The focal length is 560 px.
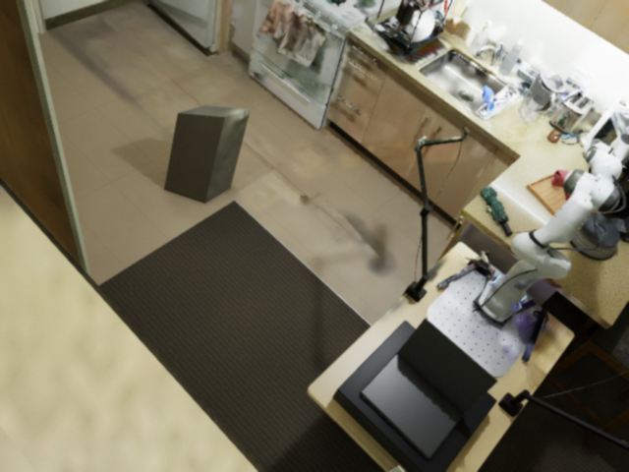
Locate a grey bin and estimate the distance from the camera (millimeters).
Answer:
(223,137), 3217 millimeters

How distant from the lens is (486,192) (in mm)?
2814

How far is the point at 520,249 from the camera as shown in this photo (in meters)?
2.342

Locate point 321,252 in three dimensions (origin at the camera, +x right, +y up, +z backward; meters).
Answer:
(0.046, -0.101, -3.523)

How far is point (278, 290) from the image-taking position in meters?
3.298

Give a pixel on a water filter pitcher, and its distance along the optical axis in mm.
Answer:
(528, 108), 3213 mm

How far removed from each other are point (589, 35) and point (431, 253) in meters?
1.549

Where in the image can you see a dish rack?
[418,14]

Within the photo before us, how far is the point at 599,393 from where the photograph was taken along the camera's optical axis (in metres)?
3.313

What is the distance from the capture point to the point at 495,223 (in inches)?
108.61

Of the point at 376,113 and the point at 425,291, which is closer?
the point at 425,291

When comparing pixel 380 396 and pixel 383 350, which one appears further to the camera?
pixel 383 350

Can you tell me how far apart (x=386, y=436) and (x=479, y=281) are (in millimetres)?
955

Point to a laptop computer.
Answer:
(433, 365)

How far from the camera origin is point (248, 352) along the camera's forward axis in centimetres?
303.4

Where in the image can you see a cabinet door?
[401,117]

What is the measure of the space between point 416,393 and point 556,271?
76.7 centimetres

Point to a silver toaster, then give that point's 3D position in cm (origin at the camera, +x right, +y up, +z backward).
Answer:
(578, 109), at (148.9, 71.3, -318.2)

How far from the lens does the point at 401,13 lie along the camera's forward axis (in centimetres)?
325.7

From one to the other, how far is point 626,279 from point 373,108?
5.998 ft

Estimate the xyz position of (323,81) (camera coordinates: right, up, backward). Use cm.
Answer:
(6.3, 104.9, -382.4)

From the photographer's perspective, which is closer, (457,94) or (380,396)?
(380,396)

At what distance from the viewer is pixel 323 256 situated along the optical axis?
350.8 cm
